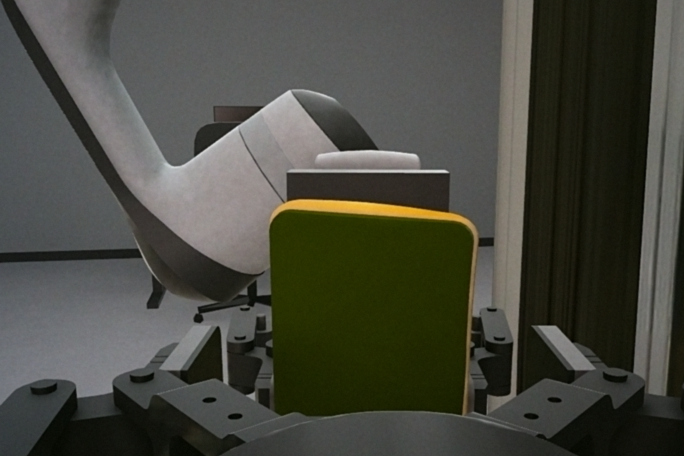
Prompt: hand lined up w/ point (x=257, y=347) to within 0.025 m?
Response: No.

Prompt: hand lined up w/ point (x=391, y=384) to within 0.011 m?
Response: No.

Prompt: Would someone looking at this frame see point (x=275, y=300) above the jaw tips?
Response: Yes.

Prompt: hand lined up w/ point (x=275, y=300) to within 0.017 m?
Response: No.

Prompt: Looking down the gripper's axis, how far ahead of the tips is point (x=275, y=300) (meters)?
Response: 0.036

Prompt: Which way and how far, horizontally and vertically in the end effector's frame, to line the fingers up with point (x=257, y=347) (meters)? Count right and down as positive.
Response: (-0.049, 0.033)

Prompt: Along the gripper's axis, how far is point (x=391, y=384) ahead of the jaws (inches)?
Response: 1.3

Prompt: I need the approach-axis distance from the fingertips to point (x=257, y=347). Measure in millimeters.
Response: 101

